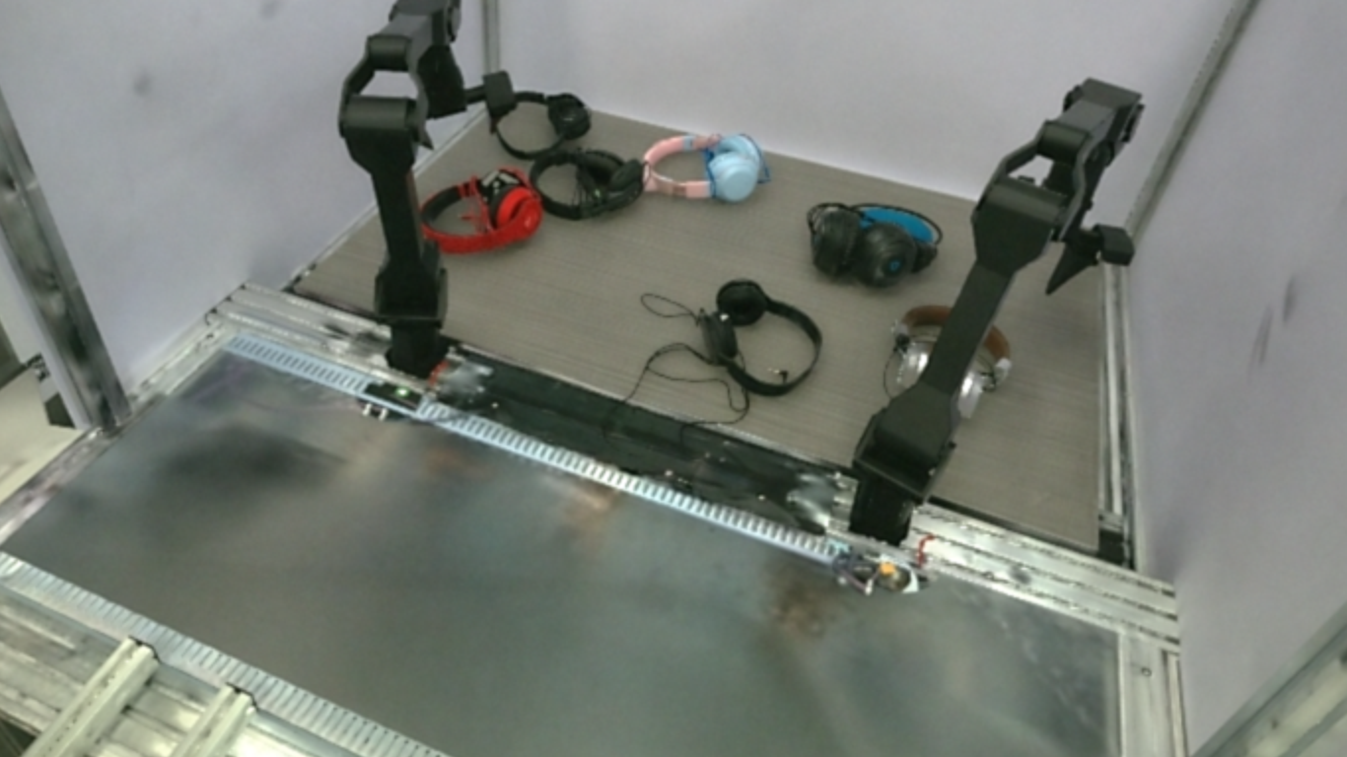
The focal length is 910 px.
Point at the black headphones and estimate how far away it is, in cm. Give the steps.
Position in the image: (742, 300)
Endpoints: (716, 311), (810, 374)
Apparent size = √((810 - 716)² + (374 - 311)²) = 113 px
Actual size ≈ 14.9 cm
Depth = focal length · actual size / apparent size = 910 · 14.9 / 113 = 120.0 cm
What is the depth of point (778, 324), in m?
1.316
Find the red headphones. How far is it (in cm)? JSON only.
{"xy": [509, 223], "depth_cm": 138.1}
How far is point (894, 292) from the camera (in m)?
1.387
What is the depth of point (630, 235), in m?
1.473
